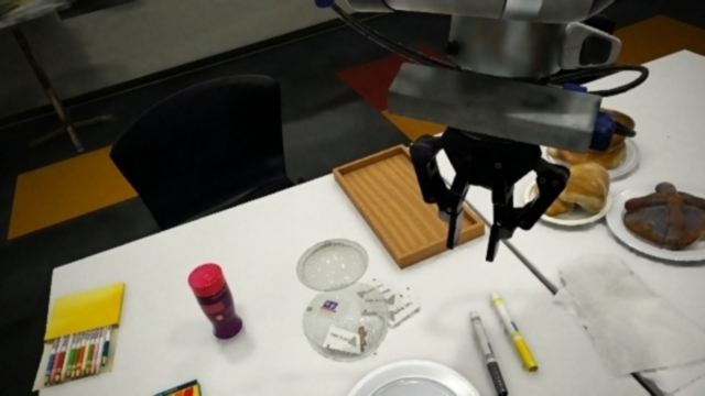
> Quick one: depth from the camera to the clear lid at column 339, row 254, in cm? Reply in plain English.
Estimated at 92.6 cm.
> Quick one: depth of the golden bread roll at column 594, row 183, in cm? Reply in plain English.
Estimated at 91.9 cm.
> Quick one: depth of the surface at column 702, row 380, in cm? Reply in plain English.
Estimated at 69.2 cm.
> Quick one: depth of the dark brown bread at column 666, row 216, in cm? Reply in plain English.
Estimated at 87.5 cm.
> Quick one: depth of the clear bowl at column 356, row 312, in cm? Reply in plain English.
Estimated at 85.1 cm.
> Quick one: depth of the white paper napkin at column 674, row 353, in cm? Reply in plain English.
Estimated at 72.1 cm.
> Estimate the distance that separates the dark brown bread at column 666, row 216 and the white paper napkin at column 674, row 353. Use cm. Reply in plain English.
Approximately 24.2 cm.
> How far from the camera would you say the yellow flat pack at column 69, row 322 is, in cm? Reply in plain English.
It's 93.6 cm away.
